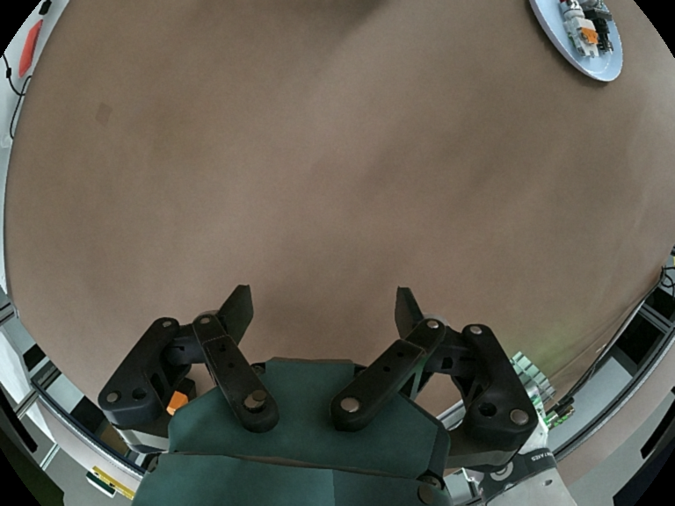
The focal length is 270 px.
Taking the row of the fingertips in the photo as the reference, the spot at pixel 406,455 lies below it.
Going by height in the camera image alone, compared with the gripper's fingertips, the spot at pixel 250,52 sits higher.
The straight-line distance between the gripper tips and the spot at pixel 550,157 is 29 cm.
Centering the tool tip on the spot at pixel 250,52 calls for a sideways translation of 8 cm to the left.
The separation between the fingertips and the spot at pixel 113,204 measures 30 cm.
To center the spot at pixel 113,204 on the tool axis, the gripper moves 27 cm to the left and 5 cm up.
